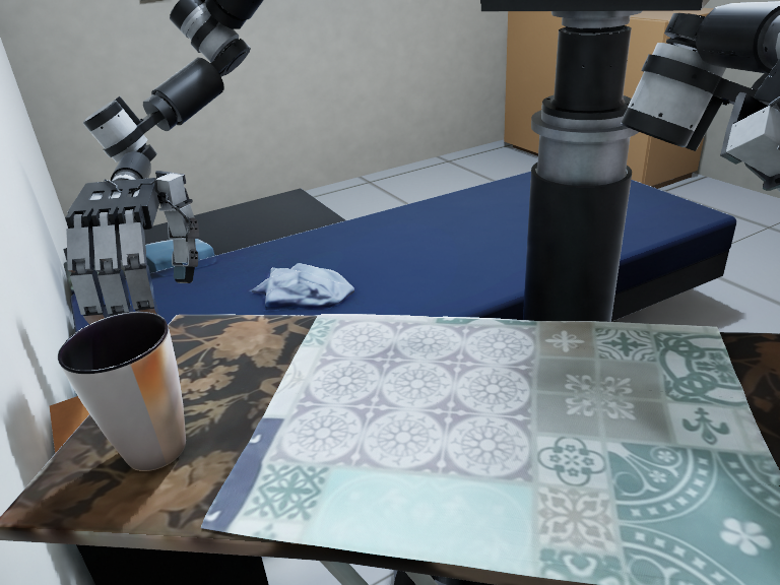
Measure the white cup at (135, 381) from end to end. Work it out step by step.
True size ≈ 14.6 cm
Edges: (99, 320), (179, 455)
Size in the image = √((179 - 99)² + (455 - 320)²) = 157 px
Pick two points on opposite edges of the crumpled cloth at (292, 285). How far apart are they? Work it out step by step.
True size ≈ 26.6 cm
Edges: (255, 287), (349, 284)
Size in the image = √((349 - 255)² + (287 - 284)²) = 94 px
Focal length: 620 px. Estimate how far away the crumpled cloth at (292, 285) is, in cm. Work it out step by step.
Depth = focal length · true size / size in the image = 620 · 26.6 / 94 = 175.4 cm
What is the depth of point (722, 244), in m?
1.983
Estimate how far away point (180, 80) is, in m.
1.076
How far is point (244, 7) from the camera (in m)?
1.074
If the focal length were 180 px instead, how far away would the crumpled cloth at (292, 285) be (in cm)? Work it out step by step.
Depth = focal length · true size / size in the image = 180 · 26.6 / 94 = 50.9 cm
